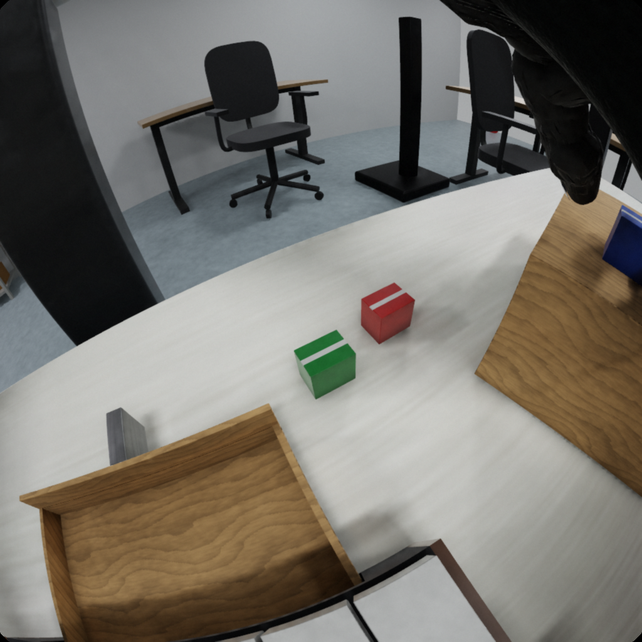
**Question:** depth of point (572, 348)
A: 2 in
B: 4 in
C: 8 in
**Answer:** B

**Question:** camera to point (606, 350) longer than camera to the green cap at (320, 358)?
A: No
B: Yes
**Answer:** A

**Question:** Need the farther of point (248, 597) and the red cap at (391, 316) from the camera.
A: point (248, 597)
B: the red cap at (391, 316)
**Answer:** B

